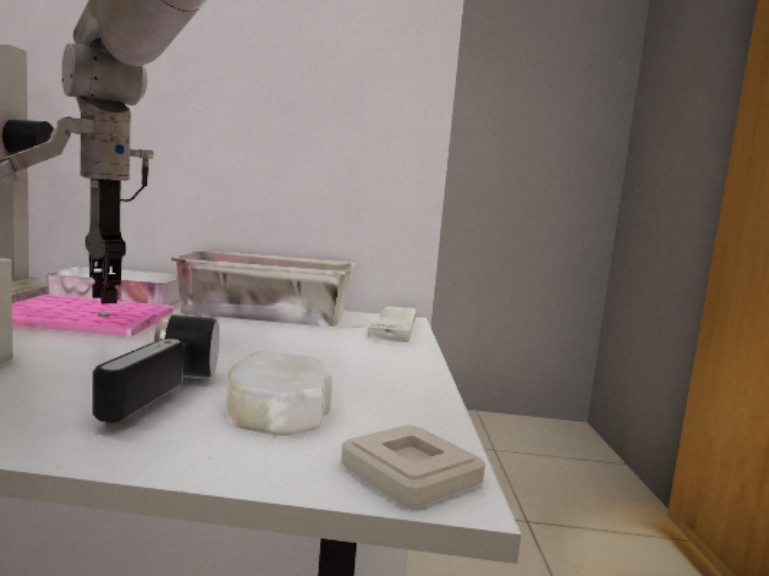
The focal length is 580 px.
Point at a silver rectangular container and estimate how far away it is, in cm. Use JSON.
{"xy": [284, 302], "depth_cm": 79.1}
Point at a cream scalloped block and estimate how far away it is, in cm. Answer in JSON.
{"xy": [269, 393], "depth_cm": 42.3}
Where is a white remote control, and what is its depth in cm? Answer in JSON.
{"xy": [383, 325], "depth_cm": 74.7}
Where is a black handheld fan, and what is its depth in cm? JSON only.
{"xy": [170, 352], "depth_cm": 46.6}
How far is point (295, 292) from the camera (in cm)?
78.7
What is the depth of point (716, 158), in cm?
179.2
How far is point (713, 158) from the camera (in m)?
1.81
